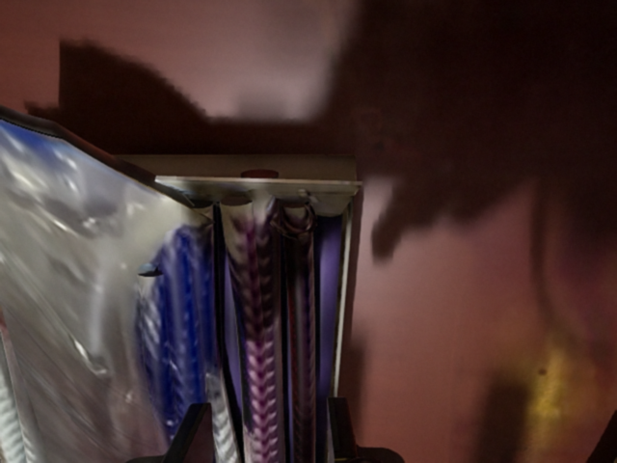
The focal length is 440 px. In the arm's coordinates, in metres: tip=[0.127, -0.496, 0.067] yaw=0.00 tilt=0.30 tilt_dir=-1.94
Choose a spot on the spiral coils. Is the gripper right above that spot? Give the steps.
Spiral coils: at (255, 299)
Going straight down, the gripper lands at: (290, 339)
Gap right in the picture ≈ -0.013 m
Gap up in the picture ≈ 0.026 m
Picture right, in the arm's axes = (cos(yaw), sin(yaw)) = (cos(0.00), sin(0.00)) = (1.000, 0.000)
Picture up, in the arm's axes = (-sin(yaw), cos(yaw)) = (0.000, 1.000)
Move = gap right × picture right + gap up × picture up = -0.013 × (1.000, 0.000) + 0.026 × (0.000, 1.000) = (-0.013, 0.026) m
Goal = tip + move = (0.127, -0.496) + (-0.013, 0.026) = (0.114, -0.470) m
Length of the move = √((-0.013)² + 0.026²) = 0.029 m
Lined up (within 0.02 m)? 0.029 ≥ 0.02, so no
